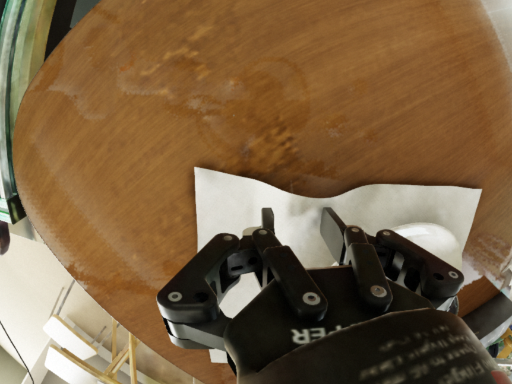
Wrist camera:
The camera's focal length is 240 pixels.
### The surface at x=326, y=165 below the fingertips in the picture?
No

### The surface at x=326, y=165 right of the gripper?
Yes

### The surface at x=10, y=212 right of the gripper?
No

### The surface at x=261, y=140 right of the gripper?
No

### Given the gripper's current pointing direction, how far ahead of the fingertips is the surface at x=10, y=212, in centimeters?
3.7 centimeters

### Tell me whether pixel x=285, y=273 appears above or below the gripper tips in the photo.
Below

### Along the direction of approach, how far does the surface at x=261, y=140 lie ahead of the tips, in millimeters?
35 millimeters

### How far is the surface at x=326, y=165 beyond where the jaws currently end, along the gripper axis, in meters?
0.035 meters

